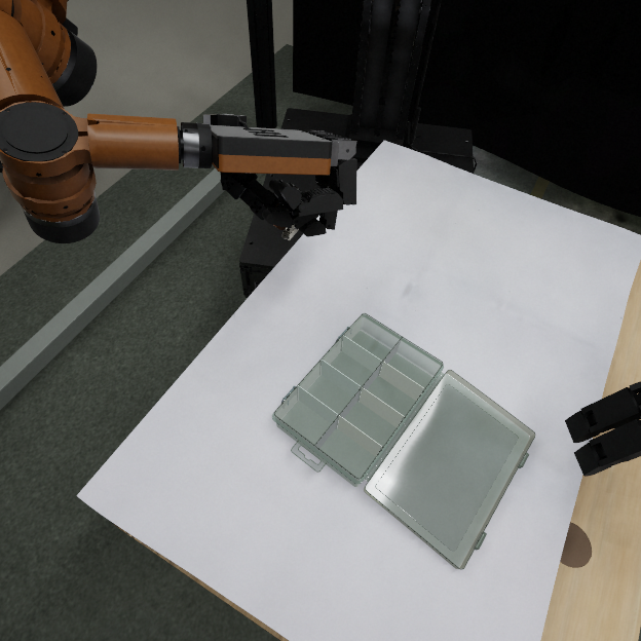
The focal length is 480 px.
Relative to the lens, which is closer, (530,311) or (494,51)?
(530,311)

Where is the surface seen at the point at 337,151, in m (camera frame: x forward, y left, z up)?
(0.509, -0.018, 0.178)

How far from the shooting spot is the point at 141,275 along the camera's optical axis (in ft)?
5.11

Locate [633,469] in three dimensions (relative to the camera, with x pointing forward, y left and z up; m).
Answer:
(0.620, -0.400, -0.191)

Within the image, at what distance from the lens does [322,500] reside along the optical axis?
0.56 meters

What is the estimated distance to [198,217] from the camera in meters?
1.71

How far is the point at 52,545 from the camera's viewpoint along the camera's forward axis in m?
1.11

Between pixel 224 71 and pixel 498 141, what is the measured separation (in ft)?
4.27

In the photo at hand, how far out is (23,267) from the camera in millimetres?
1557

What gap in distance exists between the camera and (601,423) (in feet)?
1.50

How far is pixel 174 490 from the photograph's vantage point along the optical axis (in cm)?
56.3

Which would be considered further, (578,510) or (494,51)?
(494,51)

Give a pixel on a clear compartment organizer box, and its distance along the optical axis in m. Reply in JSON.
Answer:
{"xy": [363, 414], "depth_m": 0.624}

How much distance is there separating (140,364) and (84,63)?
0.87 meters

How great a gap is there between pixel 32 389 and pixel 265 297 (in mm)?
952

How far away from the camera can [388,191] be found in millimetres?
866

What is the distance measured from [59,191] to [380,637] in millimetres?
555

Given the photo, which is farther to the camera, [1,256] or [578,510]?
[1,256]
